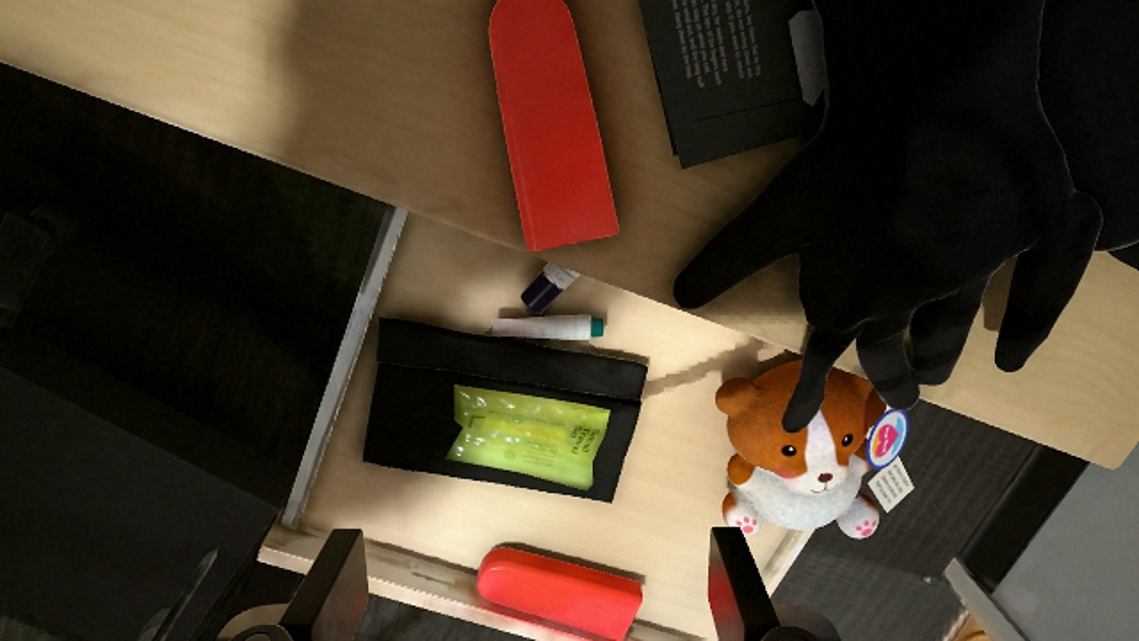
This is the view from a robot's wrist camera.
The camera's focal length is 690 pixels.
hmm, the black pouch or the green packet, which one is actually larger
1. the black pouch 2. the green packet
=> 1
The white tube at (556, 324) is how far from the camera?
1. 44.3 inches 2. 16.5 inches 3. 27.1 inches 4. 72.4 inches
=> 2
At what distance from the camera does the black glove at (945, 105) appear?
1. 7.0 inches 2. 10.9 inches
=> 2
